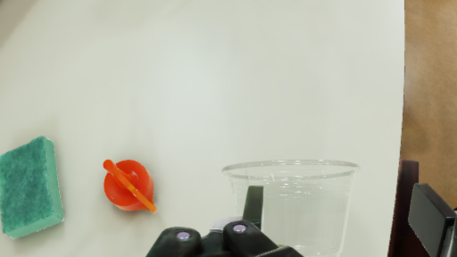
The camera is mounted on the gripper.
sideways and up-down fingertip shift to the orange bottle cap seen at (129, 195): 5.8 in left, 1.8 in down
depth at the orange bottle cap seen at (129, 195): 10.4 in
sideways and up-down fingertip shift to the surface at (386, 252): 2.4 in right, 3.4 in down
